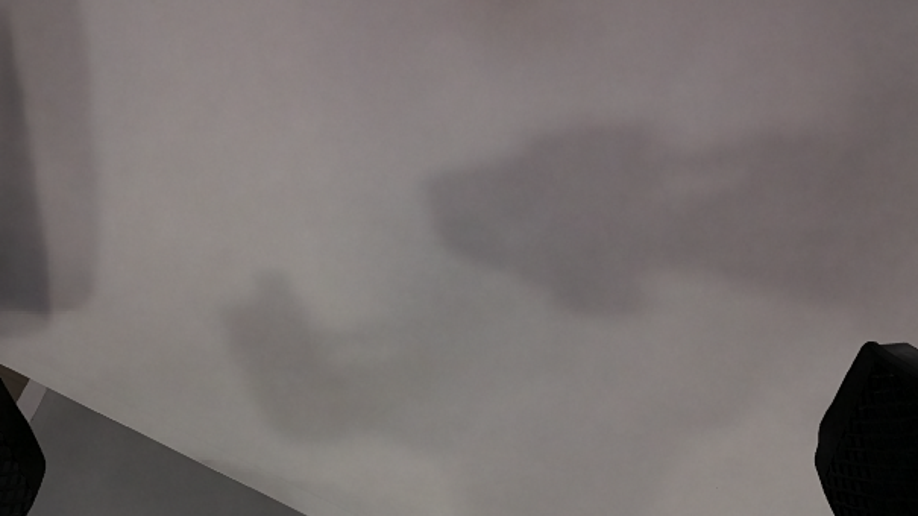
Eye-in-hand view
The arm's lateral step to align the jaws with pixel column 278, row 223 is 0.04 m left.
The arm's lateral step to align the jaws with pixel column 11, row 258 is 0.11 m left.
To center on pixel column 319, row 88, the arm must translate left.
To bring the jaws onto pixel column 319, row 88 vertically in the wrist view, the gripper should travel 0.03 m up.
